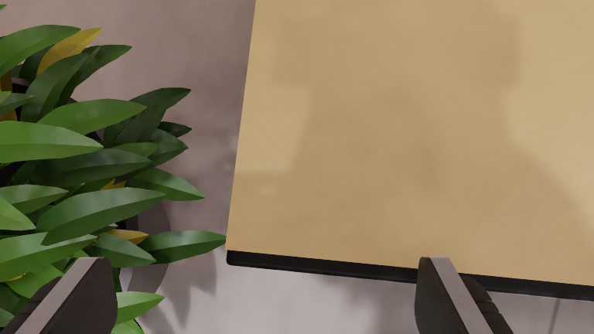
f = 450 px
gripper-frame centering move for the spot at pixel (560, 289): right: 10.8cm / down: 2.7cm
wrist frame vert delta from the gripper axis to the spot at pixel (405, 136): up: 2.3cm
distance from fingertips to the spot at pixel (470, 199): 9.2cm
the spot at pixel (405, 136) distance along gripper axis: 6.5cm
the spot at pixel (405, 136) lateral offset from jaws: right: 5.3cm
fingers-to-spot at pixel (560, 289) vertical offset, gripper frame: down: 2.7cm
